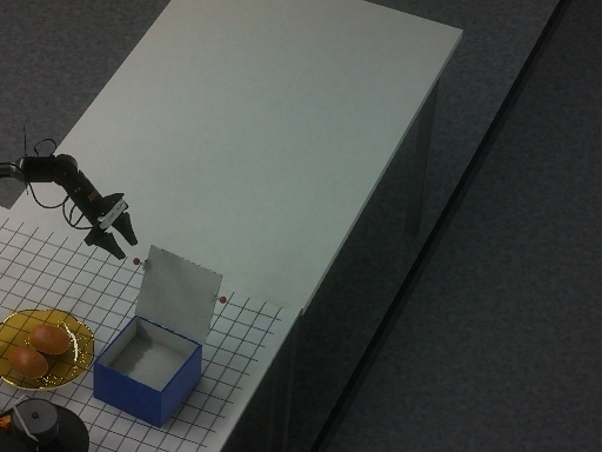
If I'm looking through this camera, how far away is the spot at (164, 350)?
4.55 m from the camera.
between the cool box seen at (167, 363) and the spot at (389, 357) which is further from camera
The farther one is the spot at (389, 357).
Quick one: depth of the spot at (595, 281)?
The spot at (595, 281) sits about 5.97 m away.
